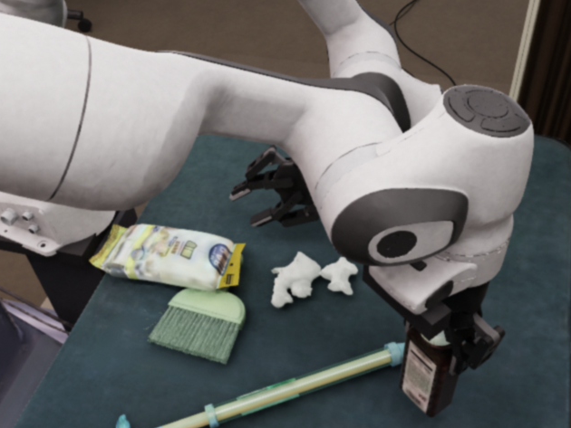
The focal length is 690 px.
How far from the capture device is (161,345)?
0.998m

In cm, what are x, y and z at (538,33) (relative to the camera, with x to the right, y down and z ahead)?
(53.9, -38.5, 146.9)

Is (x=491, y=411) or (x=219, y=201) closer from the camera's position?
(x=491, y=411)

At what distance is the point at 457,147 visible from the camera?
1.706ft

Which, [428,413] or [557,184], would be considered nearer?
[428,413]

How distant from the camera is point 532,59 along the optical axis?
59.75 inches

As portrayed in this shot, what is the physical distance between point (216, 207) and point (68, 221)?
244mm

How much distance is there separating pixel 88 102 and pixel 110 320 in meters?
0.693

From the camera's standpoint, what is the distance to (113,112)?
0.408 meters

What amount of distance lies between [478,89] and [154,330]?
629 millimetres

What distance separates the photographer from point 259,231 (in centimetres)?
114.5

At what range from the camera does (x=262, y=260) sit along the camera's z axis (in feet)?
3.616

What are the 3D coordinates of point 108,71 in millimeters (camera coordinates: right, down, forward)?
(-106, -86, 414)

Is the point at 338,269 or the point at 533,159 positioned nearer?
the point at 338,269

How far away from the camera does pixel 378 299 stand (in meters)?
1.035

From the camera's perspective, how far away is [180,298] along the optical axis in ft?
3.415

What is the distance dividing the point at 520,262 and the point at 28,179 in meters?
0.841

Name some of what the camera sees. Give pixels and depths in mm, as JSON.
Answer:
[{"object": "white tissue", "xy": [305, 263], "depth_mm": 1059}, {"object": "green hand brush", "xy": [208, 318], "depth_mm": 1013}, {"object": "dark brown bottle", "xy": [431, 395], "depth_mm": 801}]
